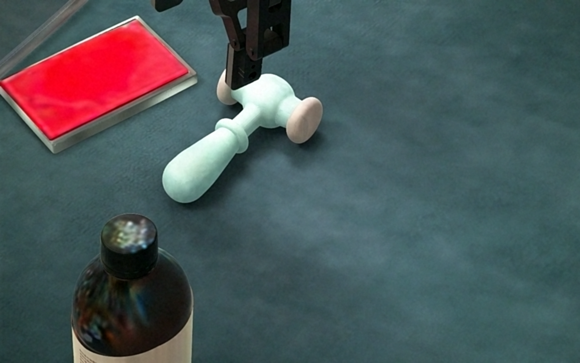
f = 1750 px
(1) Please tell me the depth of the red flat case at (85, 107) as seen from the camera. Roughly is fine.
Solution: Approx. 1.2 m
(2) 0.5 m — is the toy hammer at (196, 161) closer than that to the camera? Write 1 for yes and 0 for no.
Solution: 0
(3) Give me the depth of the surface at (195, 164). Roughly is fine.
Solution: Approx. 1.2 m
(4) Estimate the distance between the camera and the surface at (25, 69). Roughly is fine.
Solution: Approx. 1.3 m
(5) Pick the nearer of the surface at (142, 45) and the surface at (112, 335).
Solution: The surface at (112, 335)
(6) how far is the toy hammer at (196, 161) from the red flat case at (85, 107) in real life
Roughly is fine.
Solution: Approx. 0.1 m
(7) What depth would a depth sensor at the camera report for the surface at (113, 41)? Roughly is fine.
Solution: Approx. 1.3 m
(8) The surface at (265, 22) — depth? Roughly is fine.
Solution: Approx. 1.0 m
